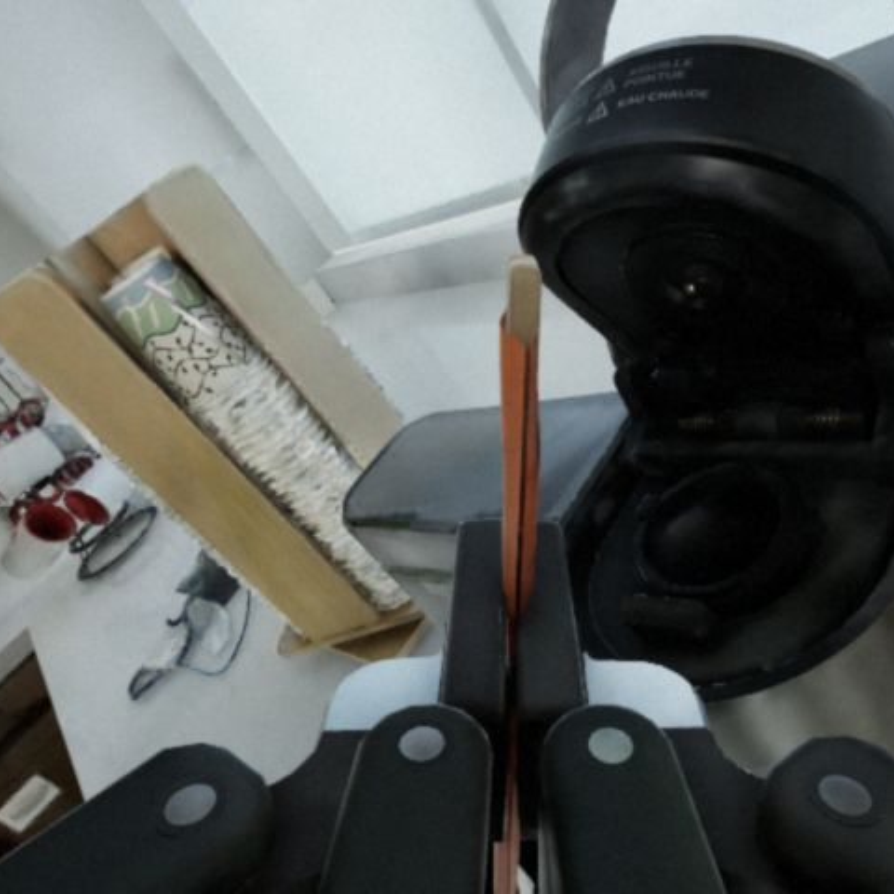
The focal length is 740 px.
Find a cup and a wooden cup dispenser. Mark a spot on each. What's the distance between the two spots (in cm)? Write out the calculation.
Cup: at (203, 375), depth ≈ 60.7 cm
Wooden cup dispenser: at (127, 416), depth ≈ 62.2 cm
Offset across the image ≈ 7.7 cm
Depth offset = 62.2 - 60.7 = 1.5 cm
Total distance = √(offset across the image² + depth offset²) = √(7.7² + 1.5²) = 7.8 cm
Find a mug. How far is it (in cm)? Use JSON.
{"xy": [25, 546], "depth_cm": 127.7}
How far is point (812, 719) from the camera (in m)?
0.179
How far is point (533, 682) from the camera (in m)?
0.077
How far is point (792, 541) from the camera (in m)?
0.204
